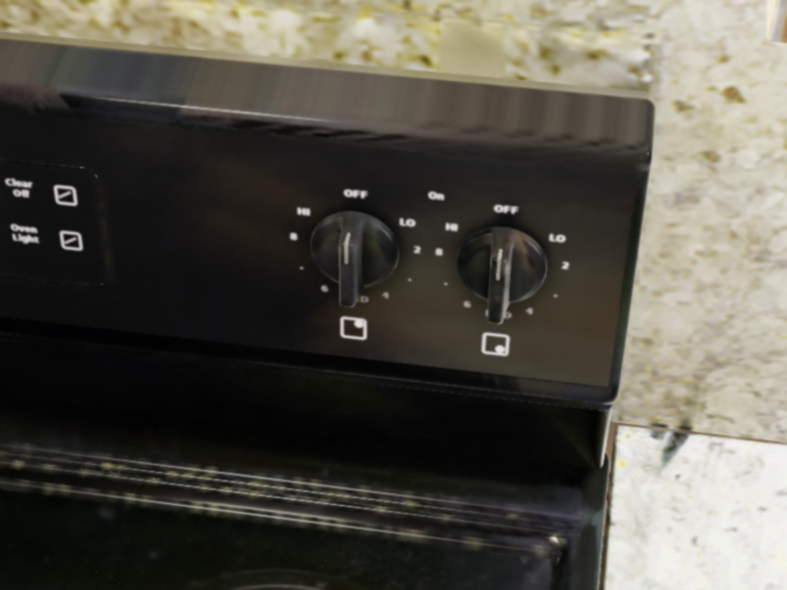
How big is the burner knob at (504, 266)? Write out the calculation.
True span: about 4.2 cm
Endpoints: (469, 290), (538, 244)
Span in pixels = sqrt((538 - 469)^2 + (290 - 244)^2) = 83 px
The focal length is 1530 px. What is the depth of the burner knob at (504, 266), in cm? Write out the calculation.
Depth = focal length * true span / span in pixels = 1530 * 4.2 / 83 = 77.4 cm
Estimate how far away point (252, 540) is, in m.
0.898
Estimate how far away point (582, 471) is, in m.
0.906
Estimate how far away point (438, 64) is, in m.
0.795
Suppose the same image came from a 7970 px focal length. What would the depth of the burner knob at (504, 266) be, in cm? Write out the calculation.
Depth = focal length * true span / span in pixels = 7970 * 4.2 / 83 = 403.3 cm
